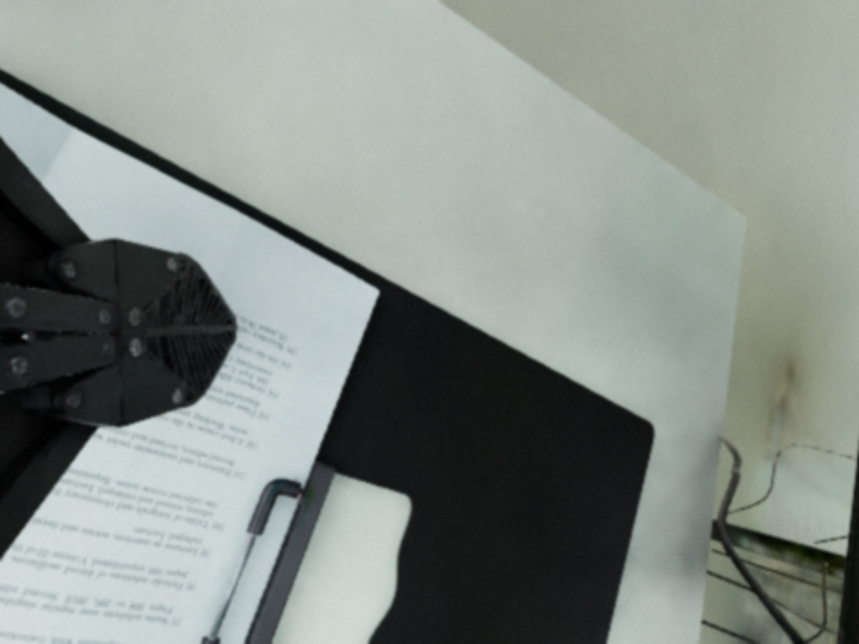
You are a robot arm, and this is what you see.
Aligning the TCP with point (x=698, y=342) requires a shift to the right.
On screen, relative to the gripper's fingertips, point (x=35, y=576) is lower.
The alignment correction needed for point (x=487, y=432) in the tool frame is 4.8 inches to the right and 2.4 inches down.
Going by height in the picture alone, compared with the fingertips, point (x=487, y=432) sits lower.
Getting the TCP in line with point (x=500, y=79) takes 5.2 inches to the right and 6.6 inches up.
